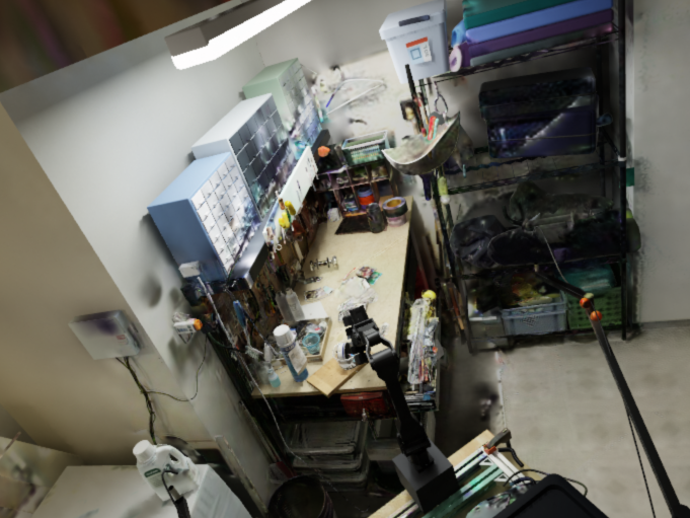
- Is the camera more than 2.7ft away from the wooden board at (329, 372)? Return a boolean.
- True
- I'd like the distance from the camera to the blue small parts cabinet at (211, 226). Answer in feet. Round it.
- 6ft
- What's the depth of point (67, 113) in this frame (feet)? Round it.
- 5ft
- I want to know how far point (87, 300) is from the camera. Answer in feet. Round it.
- 5ft
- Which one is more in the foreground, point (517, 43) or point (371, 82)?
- Point (517, 43)
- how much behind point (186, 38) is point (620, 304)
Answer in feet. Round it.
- 6ft
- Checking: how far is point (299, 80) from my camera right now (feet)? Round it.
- 9ft
